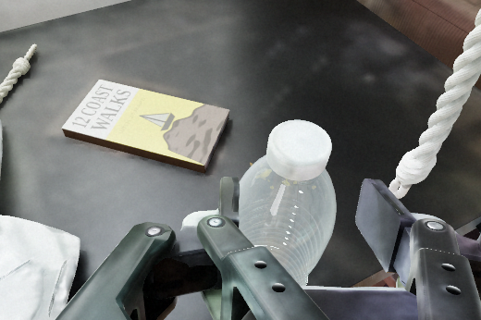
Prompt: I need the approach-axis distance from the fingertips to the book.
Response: 28.7 centimetres

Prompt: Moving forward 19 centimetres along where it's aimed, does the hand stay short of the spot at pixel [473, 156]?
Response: yes

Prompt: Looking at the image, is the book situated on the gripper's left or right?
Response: left

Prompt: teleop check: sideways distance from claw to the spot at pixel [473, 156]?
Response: right: 25.3 centimetres

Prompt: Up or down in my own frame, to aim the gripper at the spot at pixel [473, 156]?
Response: down

